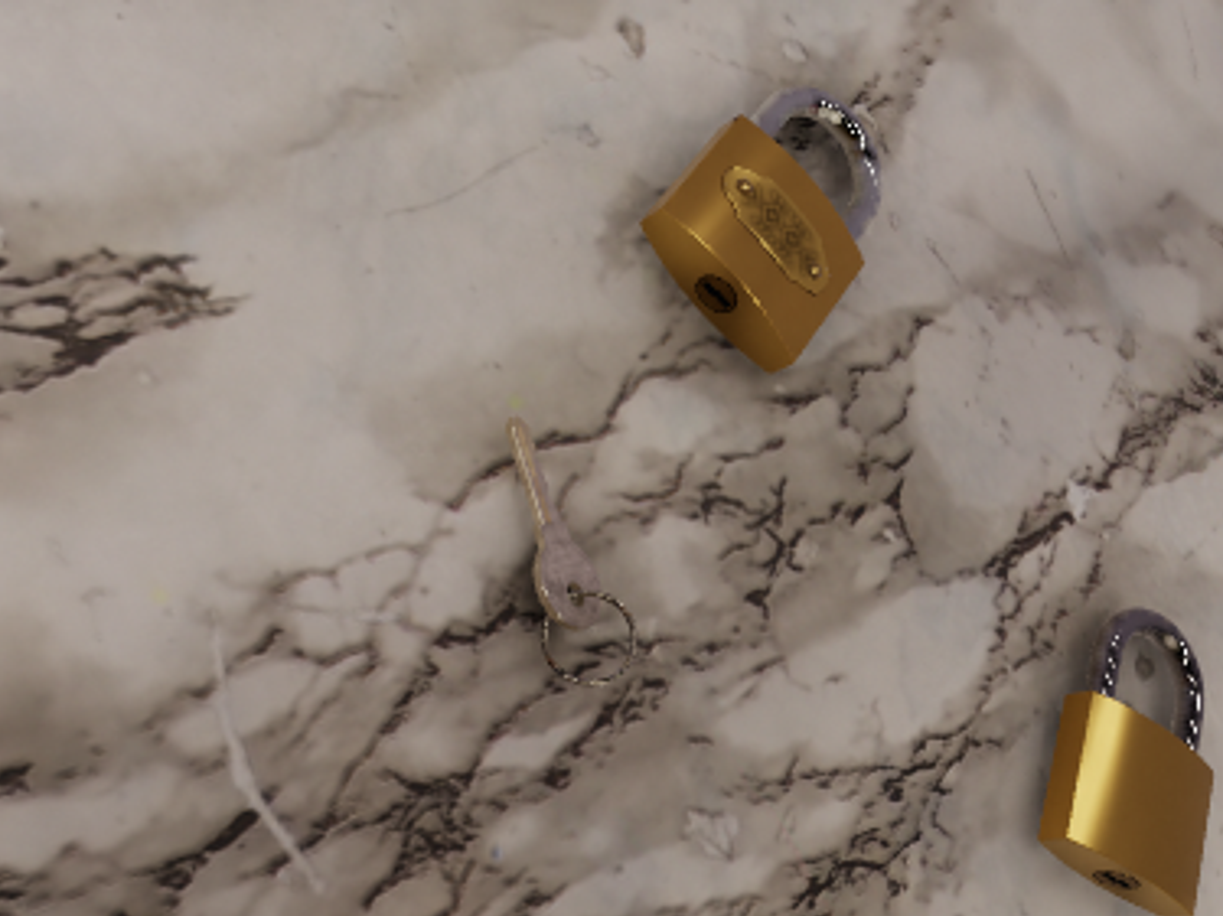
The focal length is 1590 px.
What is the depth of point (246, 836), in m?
0.225
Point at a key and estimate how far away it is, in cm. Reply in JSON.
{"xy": [572, 568], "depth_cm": 25.9}
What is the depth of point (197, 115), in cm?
24.7
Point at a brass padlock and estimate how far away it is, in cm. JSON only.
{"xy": [1107, 783], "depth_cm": 30.0}
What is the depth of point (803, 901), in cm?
27.3
